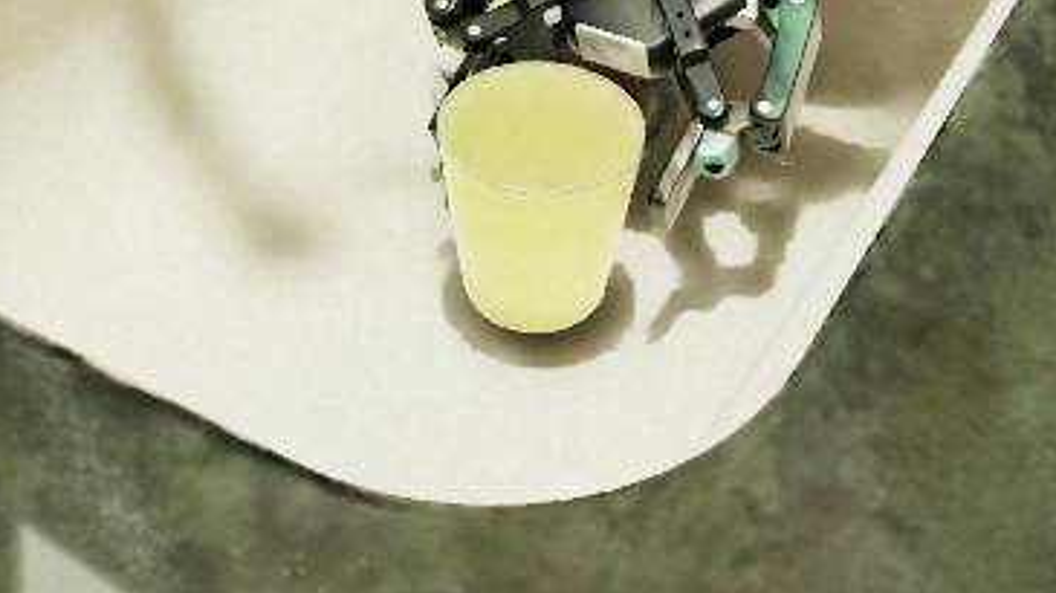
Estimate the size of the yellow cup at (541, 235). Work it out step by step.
True span: about 10.4 cm
Edge pixels: (541, 60), (541, 331)
Span in the image = 331 - 60 = 271 px
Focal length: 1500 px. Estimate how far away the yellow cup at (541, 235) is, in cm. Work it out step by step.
Distance = focal length * true span / span in the image = 1500 * 10.4 / 271 = 57.6 cm
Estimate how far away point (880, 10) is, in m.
0.740
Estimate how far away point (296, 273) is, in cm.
61.0
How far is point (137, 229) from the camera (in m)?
0.619
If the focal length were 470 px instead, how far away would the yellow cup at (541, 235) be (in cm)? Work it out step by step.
Distance = focal length * true span / span in the image = 470 * 10.4 / 271 = 18.0 cm
